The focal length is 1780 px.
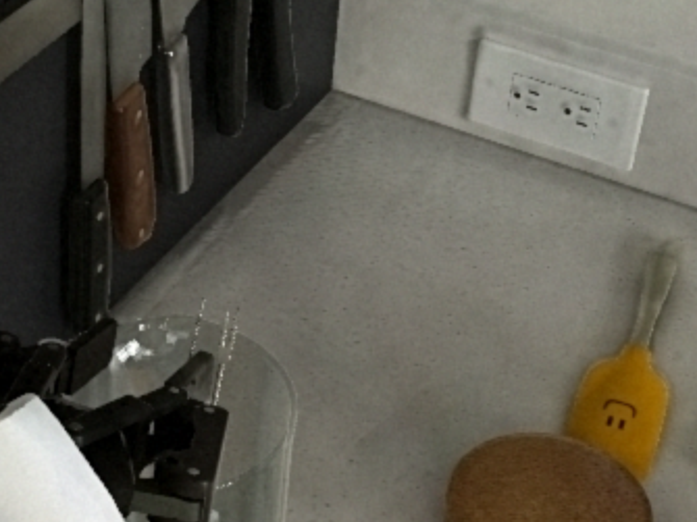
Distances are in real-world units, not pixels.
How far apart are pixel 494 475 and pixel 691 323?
0.790ft

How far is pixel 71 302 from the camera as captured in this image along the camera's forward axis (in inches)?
41.86

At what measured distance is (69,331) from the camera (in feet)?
3.610

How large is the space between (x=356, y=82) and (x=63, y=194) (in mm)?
386

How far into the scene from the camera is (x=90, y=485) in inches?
21.67

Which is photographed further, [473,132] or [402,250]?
[473,132]

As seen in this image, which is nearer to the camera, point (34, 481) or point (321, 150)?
point (34, 481)

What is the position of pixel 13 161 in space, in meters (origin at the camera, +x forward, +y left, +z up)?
(0.968, 0.183, 0.054)

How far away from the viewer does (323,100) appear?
1.366 meters

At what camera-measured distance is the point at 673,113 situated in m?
1.258

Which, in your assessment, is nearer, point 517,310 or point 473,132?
point 517,310

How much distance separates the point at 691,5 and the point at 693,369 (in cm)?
26.1

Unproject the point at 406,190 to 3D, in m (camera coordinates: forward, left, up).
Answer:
(1.280, -0.042, 0.051)

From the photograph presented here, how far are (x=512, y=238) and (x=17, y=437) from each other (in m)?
0.738

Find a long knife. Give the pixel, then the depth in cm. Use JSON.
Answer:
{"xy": [82, 300], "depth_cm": 105.9}

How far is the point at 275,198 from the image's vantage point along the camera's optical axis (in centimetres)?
125.8

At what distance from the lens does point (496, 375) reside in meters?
1.125

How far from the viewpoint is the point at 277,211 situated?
124.6 cm
